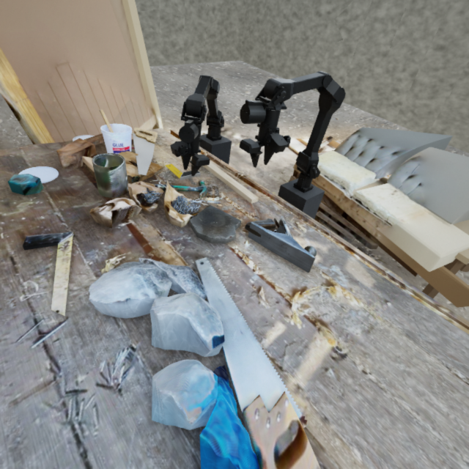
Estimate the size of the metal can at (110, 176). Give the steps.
True size ≈ 15.5 cm
Endpoints: (107, 153), (114, 197)
Apparent size = √((114 − 107)² + (197 − 153)²) = 45 px
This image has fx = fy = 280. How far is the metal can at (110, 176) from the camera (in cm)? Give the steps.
Depth = focal length × true size ÷ apparent size = 280 × 15.5 ÷ 45 = 96.4 cm
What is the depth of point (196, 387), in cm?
44.9
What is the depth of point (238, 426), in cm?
43.6
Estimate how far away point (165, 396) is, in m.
0.439
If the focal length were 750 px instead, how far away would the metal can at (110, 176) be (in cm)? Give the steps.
Depth = focal length × true size ÷ apparent size = 750 × 15.5 ÷ 45 = 258.3 cm
